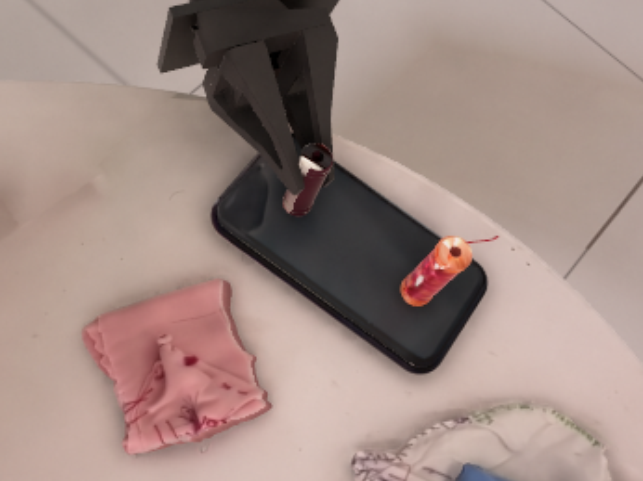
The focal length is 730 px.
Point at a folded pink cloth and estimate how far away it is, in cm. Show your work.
Location: (168, 400)
Opposite edges: (151, 297), (201, 441)
Apparent size = sqrt((201 - 151)**2 + (441 - 297)**2) = 152 px
Actual size ~ 8.3 cm
Depth = focal length * actual size / apparent size = 730 * 8.3 / 152 = 39.9 cm
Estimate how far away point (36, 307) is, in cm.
39.5
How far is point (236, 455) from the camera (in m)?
0.39
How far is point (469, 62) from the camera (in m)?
1.32
